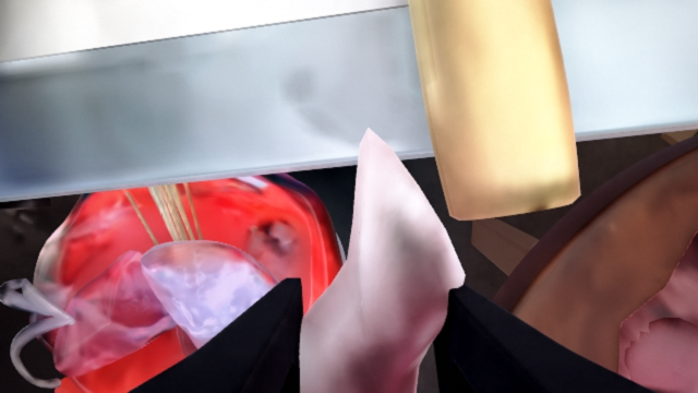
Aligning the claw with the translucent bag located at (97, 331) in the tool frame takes 22 centimetres left and 23 centimetres down.
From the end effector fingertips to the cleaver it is 5 centimetres.
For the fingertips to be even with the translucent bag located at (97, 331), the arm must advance 25 centimetres.
